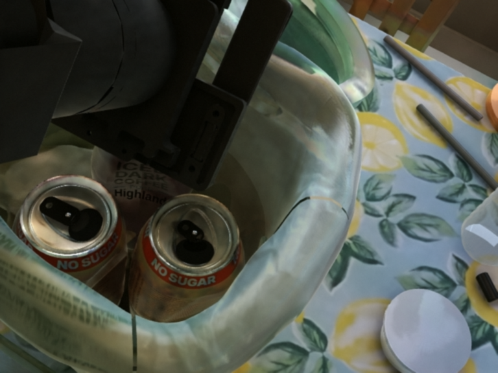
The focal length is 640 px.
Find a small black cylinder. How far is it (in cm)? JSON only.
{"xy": [483, 281], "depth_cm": 57.1}
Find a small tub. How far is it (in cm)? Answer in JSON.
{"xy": [406, 331], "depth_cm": 50.8}
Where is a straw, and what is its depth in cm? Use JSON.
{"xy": [440, 129], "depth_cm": 66.3}
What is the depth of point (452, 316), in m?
0.52
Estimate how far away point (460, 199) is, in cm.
62.8
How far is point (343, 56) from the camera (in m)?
0.40
